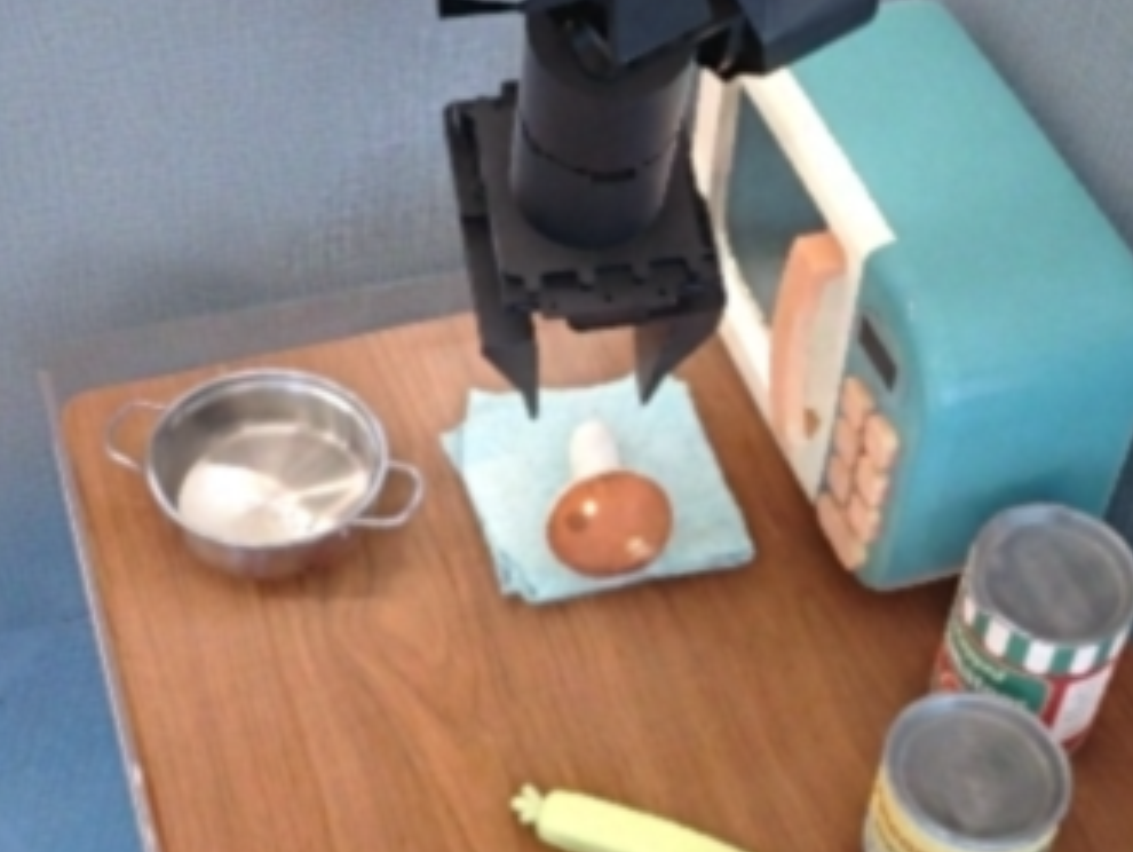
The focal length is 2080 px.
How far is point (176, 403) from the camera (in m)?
0.878
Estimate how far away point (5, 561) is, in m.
1.048
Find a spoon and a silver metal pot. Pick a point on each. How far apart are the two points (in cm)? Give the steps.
Spoon: pixel (557, 815), depth ~ 76.9 cm
Silver metal pot: pixel (279, 444), depth ~ 90.4 cm
Offset across the image ~ 18.1 cm
Depth offset = 90.4 - 76.9 = 13.5 cm
Straight-line distance = sqrt(offset across the image**2 + depth offset**2) = sqrt(18.1**2 + 13.5**2) = 22.6 cm
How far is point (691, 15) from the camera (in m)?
0.641
